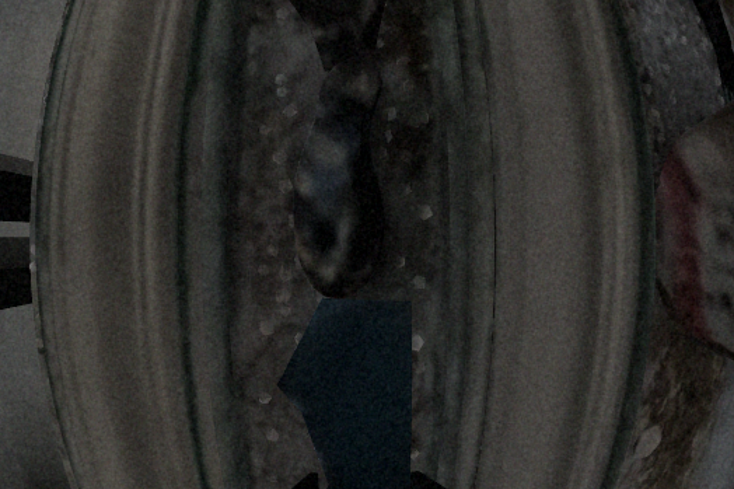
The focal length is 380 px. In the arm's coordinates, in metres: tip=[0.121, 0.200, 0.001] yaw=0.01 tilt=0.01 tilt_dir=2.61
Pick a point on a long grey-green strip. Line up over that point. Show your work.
Long grey-green strip: pixel (224, 461)
Going straight down, the gripper lands at: (361, 419)
Error right in the picture ~ -0.062 m
Error up in the picture ~ -0.019 m
Picture right, in the arm's axes = (cos(yaw), sin(yaw)) = (cos(0.01), sin(0.01)) = (1.000, 0.010)
Picture up, in the arm's axes = (-sin(yaw), cos(yaw)) = (-0.010, 1.000)
Move = error right * picture right + error up * picture up = -0.062 * (1.000, 0.010) + (-0.019) * (-0.010, 1.000) = (-0.062, -0.020) m
Target = tip + move = (0.121, 0.200) + (-0.062, -0.020) = (0.059, 0.180) m
Distance to move = sqrt((-0.062)**2 + (-0.020)**2) = 0.065 m
Lined up before the move (within 0.02 m)? 0.065 >= 0.02, so no
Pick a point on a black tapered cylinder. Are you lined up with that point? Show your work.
Black tapered cylinder: pixel (726, 59)
Going straight down, the gripper lands at: (361, 419)
Error right in the picture ~ 0.260 m
Error up in the picture ~ 0.206 m
Picture right, in the arm's axes = (cos(yaw), sin(yaw)) = (cos(0.01), sin(0.01)) = (1.000, 0.010)
Picture up, in the arm's axes = (-sin(yaw), cos(yaw)) = (-0.010, 1.000)
Move = error right * picture right + error up * picture up = 0.260 * (1.000, 0.010) + 0.206 * (-0.010, 1.000) = (0.258, 0.209) m
Target = tip + move = (0.121, 0.200) + (0.258, 0.209) = (0.379, 0.409) m
Distance to move = sqrt(0.258**2 + 0.209**2) = 0.332 m
Lined up (within 0.02 m)? 0.332 >= 0.02, so no
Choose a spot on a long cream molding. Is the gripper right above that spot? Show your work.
Long cream molding: pixel (555, 271)
Going straight down, the gripper lands at: (361, 419)
Error right in the picture ~ 0.083 m
Error up in the picture ~ 0.070 m
Picture right, in the arm's axes = (cos(yaw), sin(yaw)) = (cos(0.01), sin(0.01)) = (1.000, 0.010)
Picture up, in the arm's axes = (-sin(yaw), cos(yaw)) = (-0.010, 1.000)
Move = error right * picture right + error up * picture up = 0.083 * (1.000, 0.010) + 0.070 * (-0.010, 1.000) = (0.082, 0.071) m
Target = tip + move = (0.121, 0.200) + (0.082, 0.071) = (0.203, 0.271) m
Distance to move = sqrt(0.082**2 + 0.071**2) = 0.108 m
Lined up (within 0.02 m)? 0.108 >= 0.02, so no
